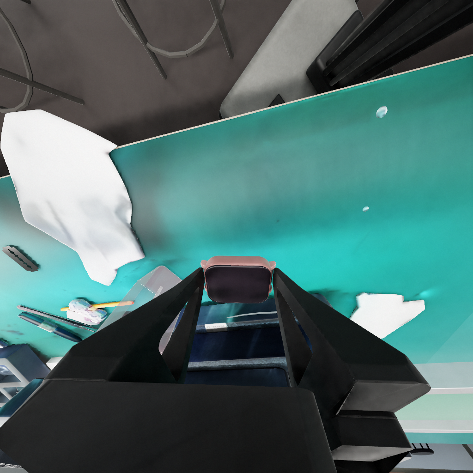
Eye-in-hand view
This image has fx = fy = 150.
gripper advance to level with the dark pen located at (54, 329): 6.0 centimeters
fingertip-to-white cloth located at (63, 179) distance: 19.3 centimeters
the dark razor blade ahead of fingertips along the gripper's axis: 6.4 centimeters
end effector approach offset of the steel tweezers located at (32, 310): 6.6 centimeters
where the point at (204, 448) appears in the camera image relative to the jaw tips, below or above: below
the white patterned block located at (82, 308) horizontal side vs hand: left
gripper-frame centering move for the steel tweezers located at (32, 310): 35.9 centimeters to the left, then 15.7 centimeters down
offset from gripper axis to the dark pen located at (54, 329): 34.2 centimeters to the left, then 20.5 centimeters down
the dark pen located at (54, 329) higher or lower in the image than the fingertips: lower
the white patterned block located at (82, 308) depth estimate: 23.8 centimeters
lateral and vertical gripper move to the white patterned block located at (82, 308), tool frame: 24.7 centimeters to the left, then 13.3 centimeters down
